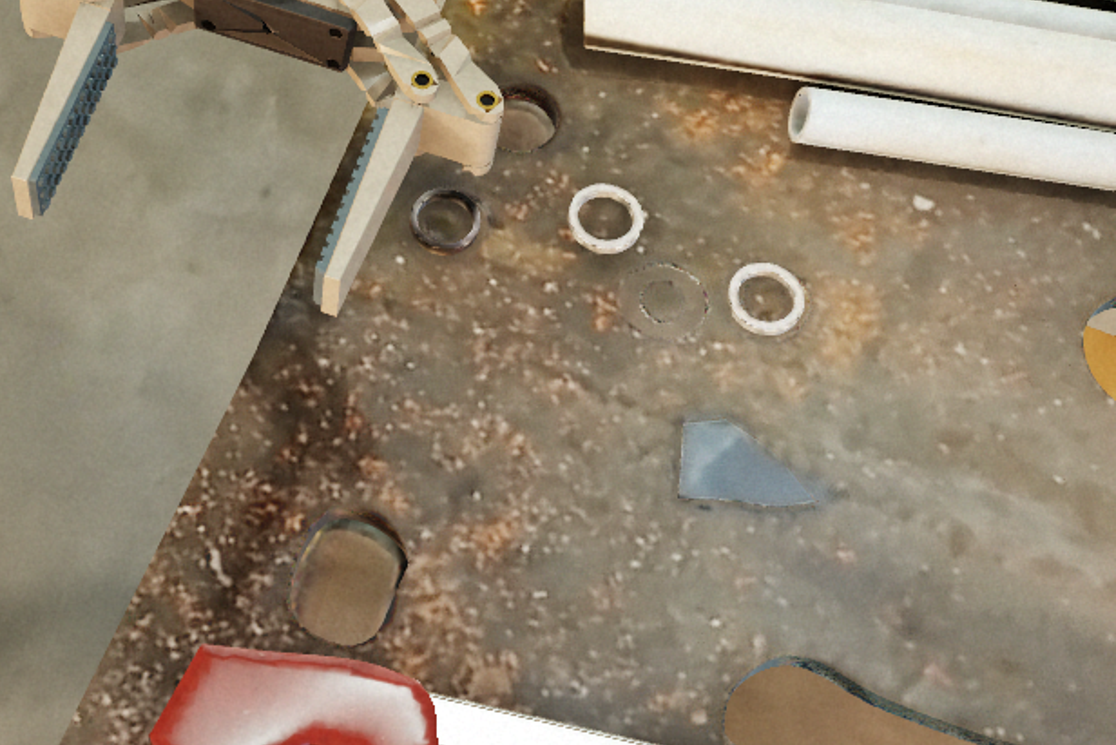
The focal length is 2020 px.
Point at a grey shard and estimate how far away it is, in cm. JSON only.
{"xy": [765, 479], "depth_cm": 68.9}
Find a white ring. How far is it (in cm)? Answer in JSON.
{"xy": [631, 207], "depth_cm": 73.3}
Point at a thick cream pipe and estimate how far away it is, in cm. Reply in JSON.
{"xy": [703, 26], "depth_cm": 74.4}
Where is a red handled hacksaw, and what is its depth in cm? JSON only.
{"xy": [390, 738], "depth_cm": 62.0}
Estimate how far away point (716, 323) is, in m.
0.718
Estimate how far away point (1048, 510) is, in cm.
69.4
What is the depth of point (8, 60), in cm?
166.3
